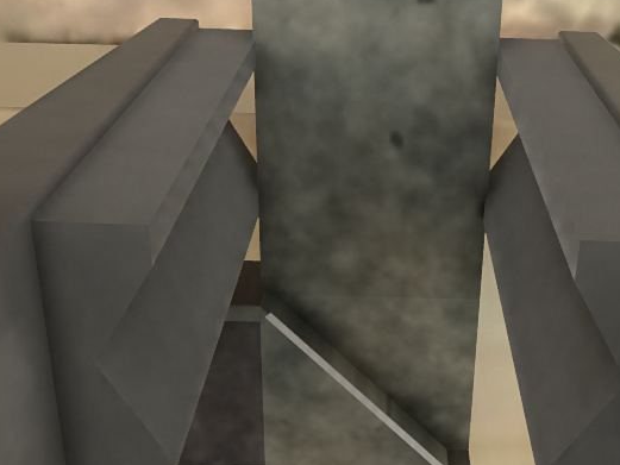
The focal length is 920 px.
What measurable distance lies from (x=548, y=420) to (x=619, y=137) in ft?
0.079

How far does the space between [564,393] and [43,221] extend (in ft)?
0.128

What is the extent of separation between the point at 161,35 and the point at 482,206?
0.137 ft

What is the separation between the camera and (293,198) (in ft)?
0.365

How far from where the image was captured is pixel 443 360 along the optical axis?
0.388 feet

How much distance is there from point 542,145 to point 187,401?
3.5 centimetres

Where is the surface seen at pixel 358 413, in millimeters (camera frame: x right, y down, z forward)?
(6, 23, 116)

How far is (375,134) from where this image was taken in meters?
0.107

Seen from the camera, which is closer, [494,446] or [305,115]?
[305,115]

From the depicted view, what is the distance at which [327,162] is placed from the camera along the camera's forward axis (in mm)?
109

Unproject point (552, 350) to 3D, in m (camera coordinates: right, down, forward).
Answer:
(0.020, 0.010, 0.073)

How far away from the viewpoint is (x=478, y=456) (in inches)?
7.90

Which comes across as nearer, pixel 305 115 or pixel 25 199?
pixel 25 199

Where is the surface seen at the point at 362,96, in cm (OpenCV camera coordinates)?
(0.6, -1.6, 10.6)

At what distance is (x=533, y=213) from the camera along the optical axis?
9.3 centimetres

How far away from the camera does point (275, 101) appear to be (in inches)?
4.20

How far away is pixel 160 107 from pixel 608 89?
0.134 ft

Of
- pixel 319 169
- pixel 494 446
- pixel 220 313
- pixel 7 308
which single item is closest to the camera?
pixel 7 308

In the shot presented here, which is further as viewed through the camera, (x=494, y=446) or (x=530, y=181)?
(x=494, y=446)

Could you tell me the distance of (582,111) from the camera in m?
0.081

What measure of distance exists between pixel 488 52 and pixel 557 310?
3.8 centimetres

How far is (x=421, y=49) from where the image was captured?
0.338ft

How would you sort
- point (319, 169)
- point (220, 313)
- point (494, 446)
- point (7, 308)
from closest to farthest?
1. point (7, 308)
2. point (220, 313)
3. point (319, 169)
4. point (494, 446)
